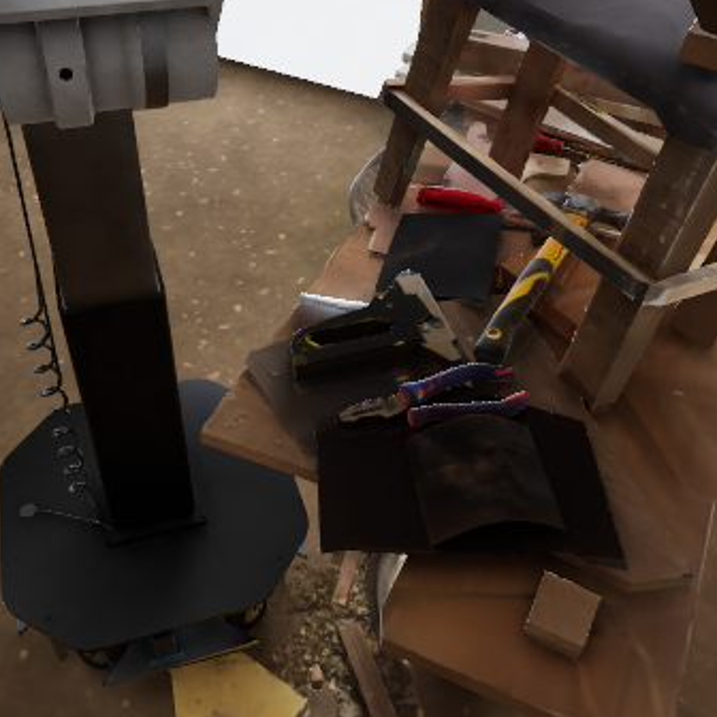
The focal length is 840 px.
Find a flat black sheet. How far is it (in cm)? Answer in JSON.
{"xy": [359, 470], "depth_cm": 71.7}
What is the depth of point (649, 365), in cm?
84.0
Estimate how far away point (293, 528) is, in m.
1.474
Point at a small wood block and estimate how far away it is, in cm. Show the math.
Location: (547, 626)
Edge pixels: (547, 646), (575, 585)
Size in the image = sqrt((575 - 547)^2 + (646 - 585)^2) = 67 px
Real size ≈ 5.0 cm
Distance from the camera = focal length * real size / size in the image = 840 * 5.0 / 67 = 62.7 cm
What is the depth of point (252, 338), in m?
2.186
